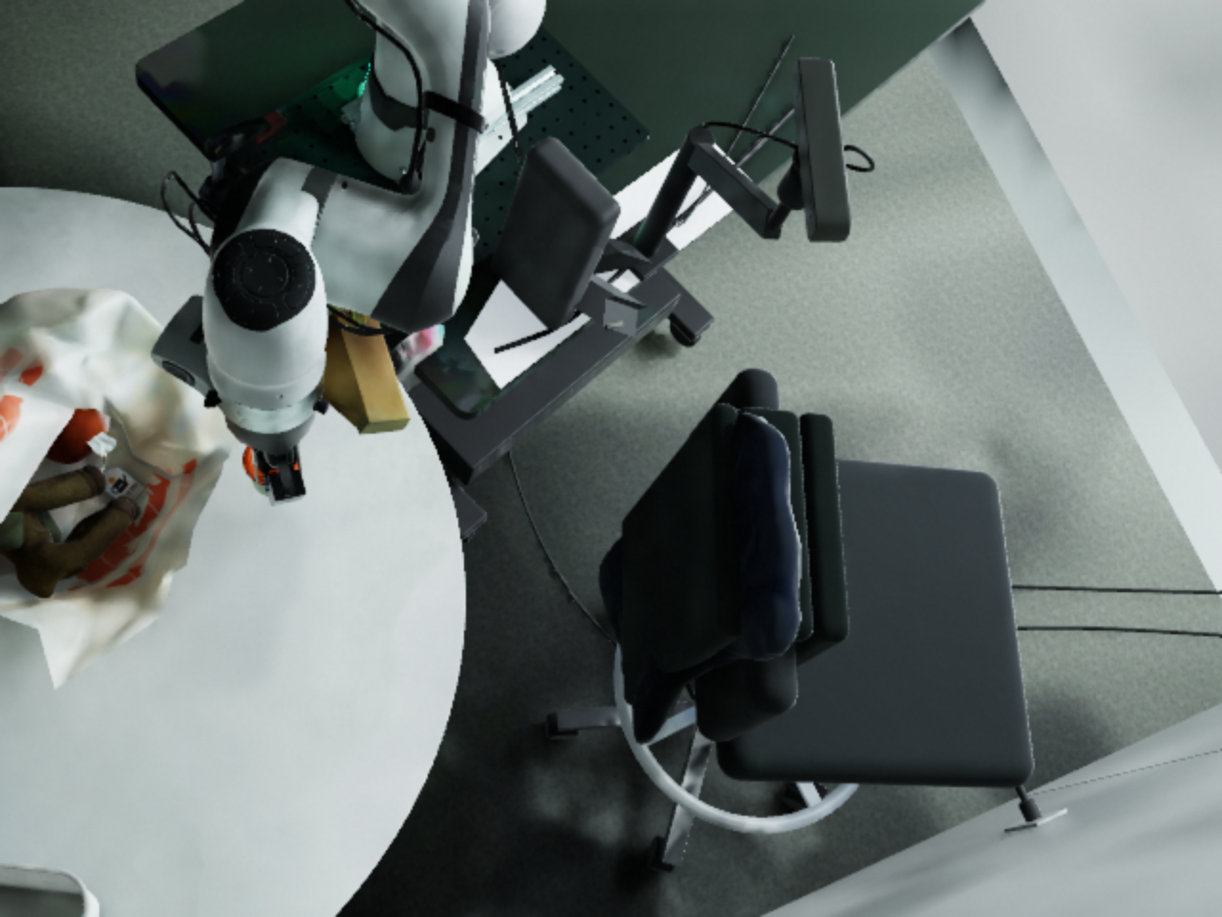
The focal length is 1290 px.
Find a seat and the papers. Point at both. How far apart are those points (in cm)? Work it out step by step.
Seat: at (894, 667), depth ≈ 169.8 cm
Papers: at (506, 314), depth ≈ 155.5 cm
Gap across the image ≈ 67.2 cm
Depth gap = 169.8 - 155.5 = 14.3 cm
Distance = √(gap across the image² + depth gap²) = √(67.2² + 14.3²) = 68.7 cm
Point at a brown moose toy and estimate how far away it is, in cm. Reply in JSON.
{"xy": [29, 564], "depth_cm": 121.7}
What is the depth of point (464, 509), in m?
2.420
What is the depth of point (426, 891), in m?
2.274
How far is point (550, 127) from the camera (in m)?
1.657
